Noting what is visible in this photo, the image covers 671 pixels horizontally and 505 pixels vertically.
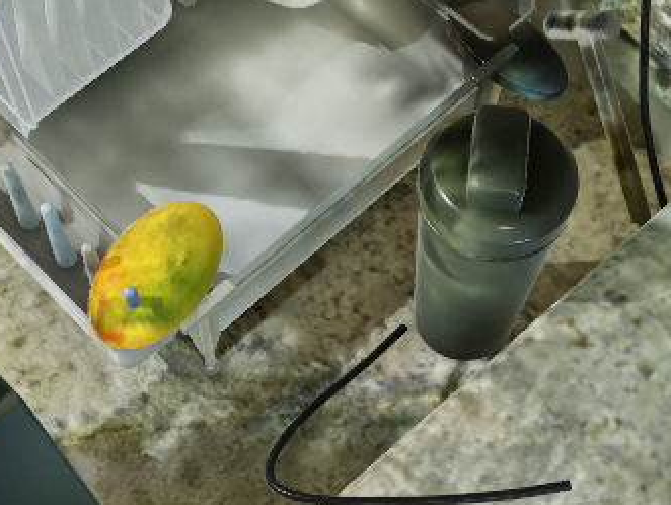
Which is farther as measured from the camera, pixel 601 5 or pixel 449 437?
pixel 601 5

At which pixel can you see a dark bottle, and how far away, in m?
(481, 278), 0.708 m

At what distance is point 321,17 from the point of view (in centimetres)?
95.2

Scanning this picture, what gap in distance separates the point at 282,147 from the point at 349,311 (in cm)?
13.5

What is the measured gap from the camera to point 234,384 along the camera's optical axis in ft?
2.72

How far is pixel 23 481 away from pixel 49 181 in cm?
26.2

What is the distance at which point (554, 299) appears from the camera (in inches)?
33.96

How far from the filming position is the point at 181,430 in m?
0.81

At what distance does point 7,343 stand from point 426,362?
0.958 feet

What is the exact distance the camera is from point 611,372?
71.1cm

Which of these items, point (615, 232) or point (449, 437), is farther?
point (615, 232)

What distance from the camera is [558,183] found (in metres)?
0.67

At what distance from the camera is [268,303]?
0.86 metres

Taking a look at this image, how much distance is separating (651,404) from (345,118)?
0.33m

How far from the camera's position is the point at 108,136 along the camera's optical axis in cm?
89.8

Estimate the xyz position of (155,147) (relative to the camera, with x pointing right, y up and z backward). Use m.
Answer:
(-0.133, 0.077, -0.894)

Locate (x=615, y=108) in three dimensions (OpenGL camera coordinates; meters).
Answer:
(0.179, 0.092, -0.781)
